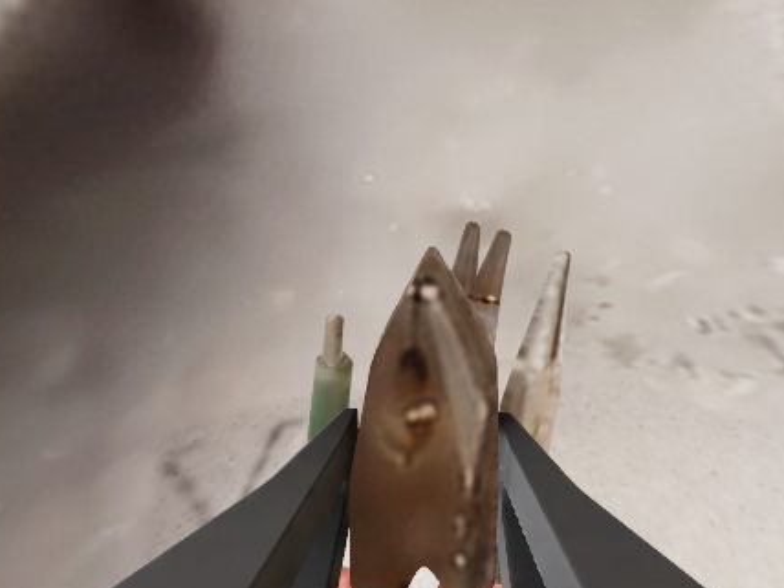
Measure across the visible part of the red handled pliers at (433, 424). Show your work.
Physical span ≈ 2.7 cm
Edge pixels: (359, 424), (498, 424)
Apparent span = 498 - 359 = 139 px
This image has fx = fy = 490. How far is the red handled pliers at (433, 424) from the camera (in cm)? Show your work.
Distance from the camera = focal length × physical span / apparent span = 490 × 2.7 / 139 = 9.5 cm
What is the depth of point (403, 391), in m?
0.094
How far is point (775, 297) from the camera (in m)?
0.105
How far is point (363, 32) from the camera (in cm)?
8.5
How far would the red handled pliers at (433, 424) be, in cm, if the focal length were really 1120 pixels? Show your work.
Distance from the camera = focal length × physical span / apparent span = 1120 × 2.7 / 139 = 21.8 cm
